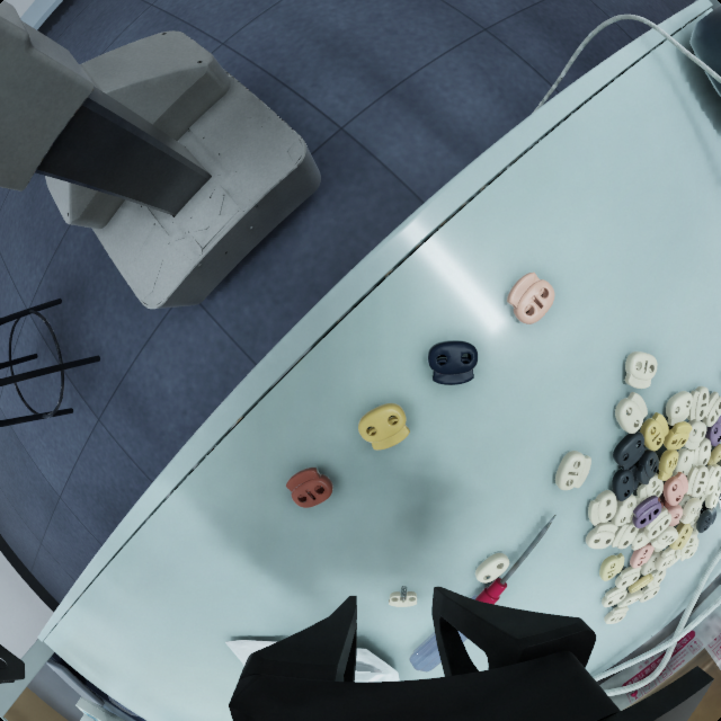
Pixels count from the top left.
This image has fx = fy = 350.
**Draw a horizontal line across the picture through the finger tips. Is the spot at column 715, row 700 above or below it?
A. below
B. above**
A. below

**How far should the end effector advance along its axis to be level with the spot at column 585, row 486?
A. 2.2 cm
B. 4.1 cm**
A. 2.2 cm

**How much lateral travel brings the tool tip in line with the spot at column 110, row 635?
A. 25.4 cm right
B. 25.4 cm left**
B. 25.4 cm left

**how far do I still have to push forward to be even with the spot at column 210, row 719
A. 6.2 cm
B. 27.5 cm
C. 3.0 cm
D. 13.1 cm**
D. 13.1 cm

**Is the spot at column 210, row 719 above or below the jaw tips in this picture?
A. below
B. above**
A. below

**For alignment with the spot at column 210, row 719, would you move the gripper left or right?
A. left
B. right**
A. left

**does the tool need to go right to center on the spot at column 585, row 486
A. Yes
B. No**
A. Yes

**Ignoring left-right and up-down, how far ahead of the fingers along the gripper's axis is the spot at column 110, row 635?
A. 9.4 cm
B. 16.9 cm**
A. 9.4 cm

